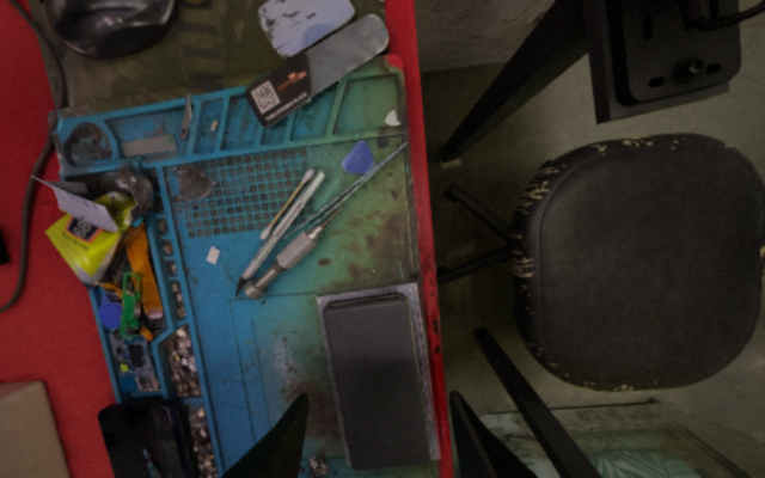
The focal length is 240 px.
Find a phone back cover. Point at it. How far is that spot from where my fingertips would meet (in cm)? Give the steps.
Where the fingertips would meet: at (380, 411), depth ≈ 14.6 cm
Phone back cover: at (368, 381), depth ≈ 20.1 cm
Ahead = object depth − fingertip depth = 20.1 − 14.6 = 5.5 cm
Right of the fingertips ≈ -1.1 cm
Down from the fingertips ≈ 1.5 cm
Total distance = √(ahead² + right² + down²) = √(5.5² + (-1.1)² + 1.5²) = 5.8 cm
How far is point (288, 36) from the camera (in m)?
0.189
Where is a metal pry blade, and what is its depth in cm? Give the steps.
Pixel: (271, 98)
Edges: (254, 112), (382, 21)
Apparent span = √((382 − 254)² + (112 − 21)²) = 157 px
Physical span ≈ 11.9 cm
Distance = focal length × physical span ÷ apparent span = 240 × 11.9 ÷ 157 = 18.2 cm
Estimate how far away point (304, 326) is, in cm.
21.7
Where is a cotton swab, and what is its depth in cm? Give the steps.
Pixel: (310, 170)
Edges: (261, 238), (313, 167)
Apparent span = √((313 − 261)² + (238 − 167)²) = 88 px
Physical span ≈ 7.6 cm
Distance = focal length × physical span ÷ apparent span = 240 × 7.6 ÷ 88 = 20.7 cm
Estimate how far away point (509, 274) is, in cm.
80.4
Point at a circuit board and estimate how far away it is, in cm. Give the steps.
Pixel: (140, 356)
Edges: (130, 339), (141, 391)
Apparent span = √((141 − 130)² + (391 − 339)²) = 53 px
Physical span ≈ 5.1 cm
Distance = focal length × physical span ÷ apparent span = 240 × 5.1 ÷ 53 = 23.1 cm
